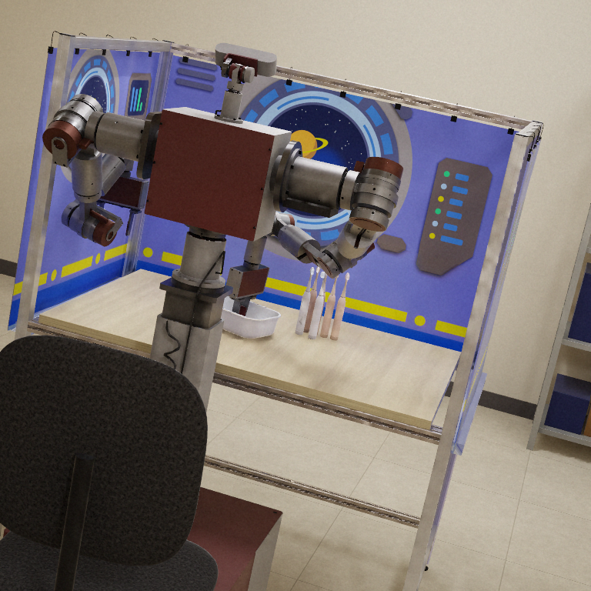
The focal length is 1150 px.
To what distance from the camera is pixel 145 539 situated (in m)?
2.122

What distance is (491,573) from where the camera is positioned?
3.876m

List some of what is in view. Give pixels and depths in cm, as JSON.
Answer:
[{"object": "white electric toothbrush", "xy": [301, 321], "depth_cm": 344.0}, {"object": "pink electric toothbrush", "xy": [323, 331], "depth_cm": 347.1}]

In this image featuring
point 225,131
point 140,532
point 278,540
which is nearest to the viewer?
point 140,532

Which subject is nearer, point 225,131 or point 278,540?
point 225,131

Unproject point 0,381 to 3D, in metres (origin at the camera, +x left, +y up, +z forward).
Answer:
(0.528, -0.153, 2.060)

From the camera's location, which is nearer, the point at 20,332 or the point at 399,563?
the point at 20,332

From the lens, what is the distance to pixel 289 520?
3961 mm

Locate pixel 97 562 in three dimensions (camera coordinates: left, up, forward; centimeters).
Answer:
(41.7, -56.2, 242.6)

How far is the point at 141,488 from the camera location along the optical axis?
2.079 metres

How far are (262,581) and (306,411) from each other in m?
1.882

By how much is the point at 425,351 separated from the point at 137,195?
100.2 cm

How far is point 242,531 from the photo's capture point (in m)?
3.102

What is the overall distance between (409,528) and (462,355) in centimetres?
140.8

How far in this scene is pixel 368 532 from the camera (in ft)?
13.121

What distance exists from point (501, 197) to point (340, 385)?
0.672 metres

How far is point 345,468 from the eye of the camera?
14.849ft

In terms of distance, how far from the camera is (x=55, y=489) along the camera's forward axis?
211.3cm
